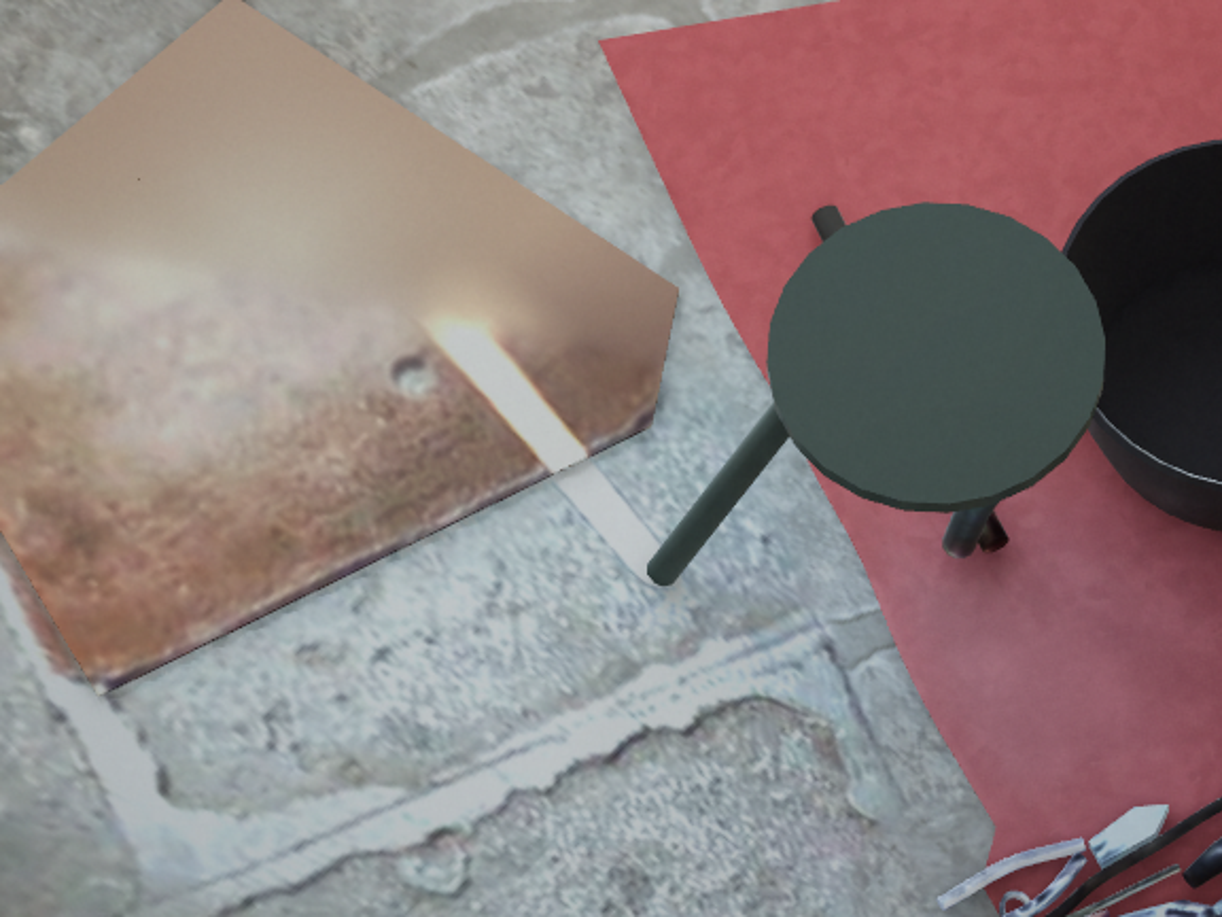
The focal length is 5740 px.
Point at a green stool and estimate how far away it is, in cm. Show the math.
Pixel: (873, 389)
Endpoints: (768, 369), (1023, 490)
Size in the image = sqrt((1023 - 768)**2 + (490 - 369)**2) = 282 px
Physical size ~ 21.8 cm
Distance = focal length * physical size / size in the image = 5740 * 21.8 / 282 = 443.7 cm
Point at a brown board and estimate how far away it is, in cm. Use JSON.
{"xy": [342, 330], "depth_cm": 479.4}
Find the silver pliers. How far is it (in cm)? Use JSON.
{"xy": [1055, 890], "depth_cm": 453.4}
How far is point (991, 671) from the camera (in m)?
4.641
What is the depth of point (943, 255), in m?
4.431
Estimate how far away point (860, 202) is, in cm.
483.9
